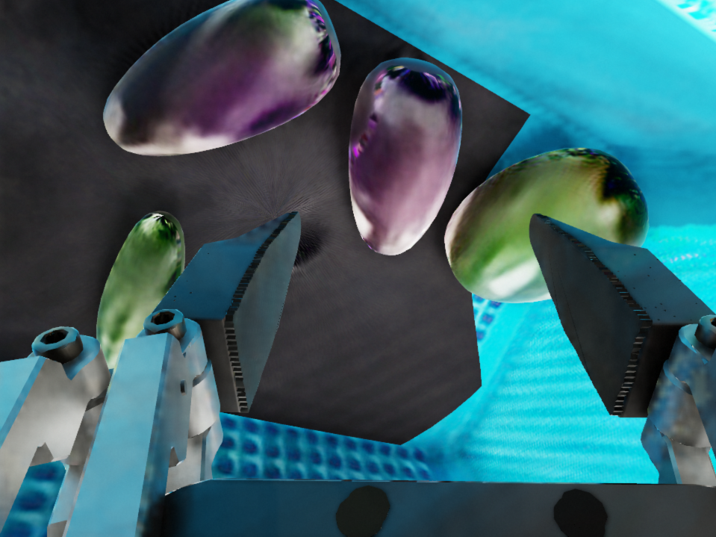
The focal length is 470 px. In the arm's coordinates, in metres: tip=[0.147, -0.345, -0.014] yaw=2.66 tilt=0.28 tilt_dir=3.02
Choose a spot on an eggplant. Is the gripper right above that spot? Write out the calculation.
Eggplant: pixel (395, 181)
Going straight down, the gripper lands at: (378, 184)
Offset right in the picture ≈ 0.006 m
Offset up in the picture ≈ 0.002 m
Picture right, in the arm's axes = (cos(yaw), sin(yaw)) = (cos(2.66), sin(2.66)) = (-0.886, 0.463)
Picture up, in the arm's axes = (-sin(yaw), cos(yaw)) = (-0.463, -0.886)
Move = offset right × picture right + offset up × picture up = 0.006 × (-0.886, 0.463) + 0.002 × (-0.463, -0.886) = (-0.006, 0.001) m
New position = tip + move = (0.147, -0.345) + (-0.006, 0.001) = (0.141, -0.344) m
Distance to move = √((-0.006)² + 0.001²) = 0.006 m
Lined up (within 0.02 m)? 0.006 < 0.02, so yes
